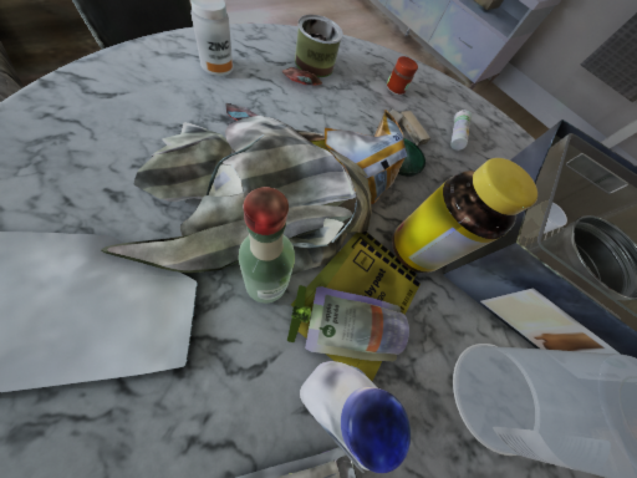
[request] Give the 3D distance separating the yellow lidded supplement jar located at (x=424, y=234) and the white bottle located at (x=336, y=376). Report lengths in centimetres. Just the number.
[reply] 19.0
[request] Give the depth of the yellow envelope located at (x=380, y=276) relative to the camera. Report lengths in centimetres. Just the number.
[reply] 33.6
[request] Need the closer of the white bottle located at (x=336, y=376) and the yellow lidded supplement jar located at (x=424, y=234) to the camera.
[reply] white bottle
